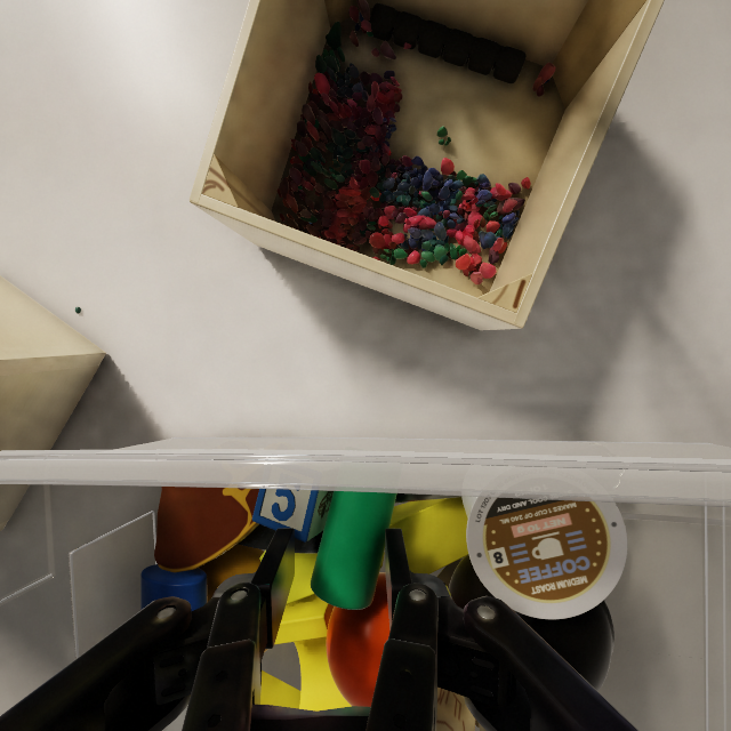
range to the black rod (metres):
0.162
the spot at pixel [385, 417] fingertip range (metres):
0.071
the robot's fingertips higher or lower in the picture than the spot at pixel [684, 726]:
higher
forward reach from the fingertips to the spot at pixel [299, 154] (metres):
0.030
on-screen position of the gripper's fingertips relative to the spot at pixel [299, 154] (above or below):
below
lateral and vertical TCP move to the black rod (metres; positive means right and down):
0.052, -0.230
